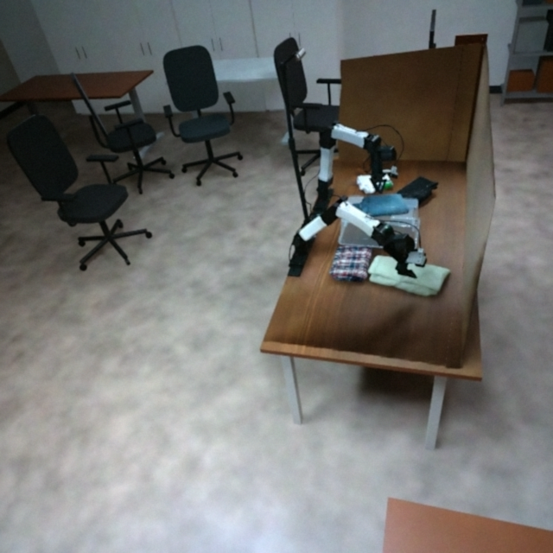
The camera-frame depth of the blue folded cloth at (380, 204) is 2.4 m.
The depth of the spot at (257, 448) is 2.4 m.
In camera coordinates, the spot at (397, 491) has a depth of 2.2 m.
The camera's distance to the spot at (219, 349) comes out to 3.0 m.
